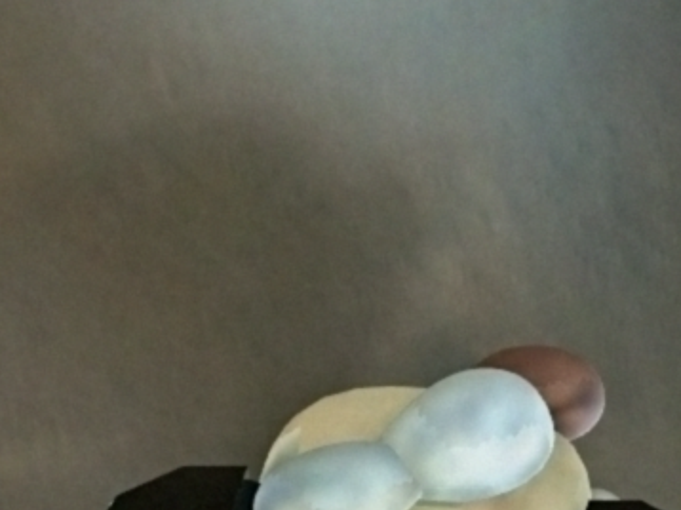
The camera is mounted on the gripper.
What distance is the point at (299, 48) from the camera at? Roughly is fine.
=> Depth: 7 in.
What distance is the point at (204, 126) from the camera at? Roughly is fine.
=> Depth: 7 in.
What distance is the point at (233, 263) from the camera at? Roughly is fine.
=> Depth: 7 in.
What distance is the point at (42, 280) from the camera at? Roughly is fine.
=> Depth: 7 in.
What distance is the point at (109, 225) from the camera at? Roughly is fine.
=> Depth: 7 in.
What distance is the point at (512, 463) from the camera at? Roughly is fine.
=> Depth: 5 in.
